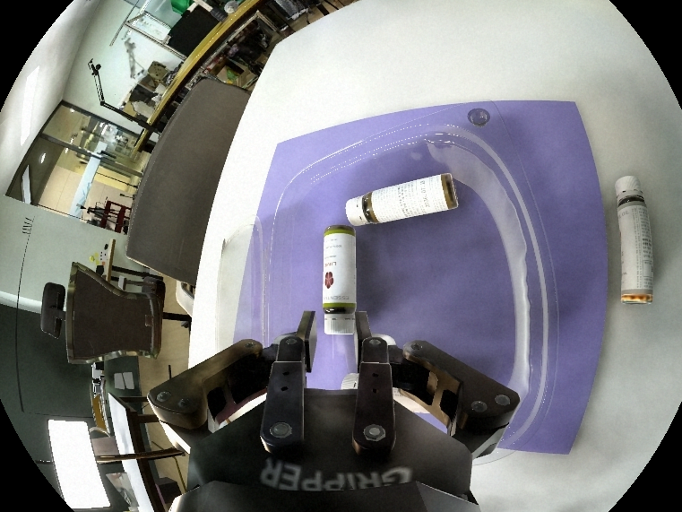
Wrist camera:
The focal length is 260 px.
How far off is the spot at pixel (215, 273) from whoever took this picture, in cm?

31.6

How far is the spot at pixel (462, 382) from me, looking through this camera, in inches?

3.1

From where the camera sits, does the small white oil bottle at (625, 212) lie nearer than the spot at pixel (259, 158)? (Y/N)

Y

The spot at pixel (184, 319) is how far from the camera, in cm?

149.4

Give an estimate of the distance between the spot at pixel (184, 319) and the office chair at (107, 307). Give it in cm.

61.4

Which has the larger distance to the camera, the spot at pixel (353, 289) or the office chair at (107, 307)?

office chair at (107, 307)

